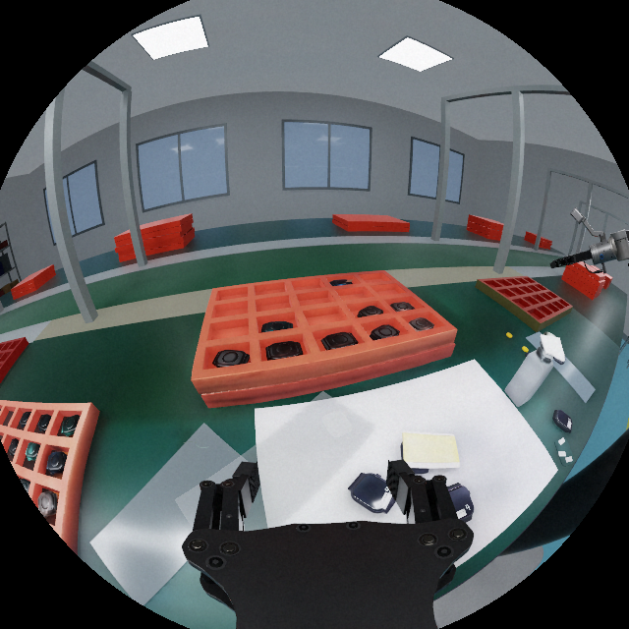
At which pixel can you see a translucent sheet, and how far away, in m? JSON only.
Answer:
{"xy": [162, 527], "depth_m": 0.147}

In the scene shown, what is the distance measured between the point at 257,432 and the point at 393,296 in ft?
1.237

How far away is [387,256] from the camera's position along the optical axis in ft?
3.071

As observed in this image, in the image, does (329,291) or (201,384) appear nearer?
(201,384)

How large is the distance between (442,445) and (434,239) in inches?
51.82

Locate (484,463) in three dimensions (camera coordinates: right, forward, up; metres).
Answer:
(0.235, 0.215, -0.206)

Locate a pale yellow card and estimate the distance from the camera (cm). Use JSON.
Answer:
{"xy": [432, 444], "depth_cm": 24.1}

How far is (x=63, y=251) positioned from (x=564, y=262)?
1424 millimetres

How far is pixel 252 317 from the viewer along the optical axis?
0.410 meters

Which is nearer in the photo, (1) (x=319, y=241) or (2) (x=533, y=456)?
(2) (x=533, y=456)

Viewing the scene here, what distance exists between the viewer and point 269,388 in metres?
0.320

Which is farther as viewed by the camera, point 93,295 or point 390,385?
point 93,295

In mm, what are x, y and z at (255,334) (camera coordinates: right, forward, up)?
(-97, 369, -33)

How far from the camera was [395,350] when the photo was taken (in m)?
0.356

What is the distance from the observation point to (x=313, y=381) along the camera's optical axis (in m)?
0.335

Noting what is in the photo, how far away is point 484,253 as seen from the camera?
1147 millimetres

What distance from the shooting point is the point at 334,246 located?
1038 millimetres

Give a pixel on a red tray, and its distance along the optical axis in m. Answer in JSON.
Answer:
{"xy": [84, 428], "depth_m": 0.209}

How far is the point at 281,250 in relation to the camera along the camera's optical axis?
0.986 m

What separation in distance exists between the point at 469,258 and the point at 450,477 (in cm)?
112.1
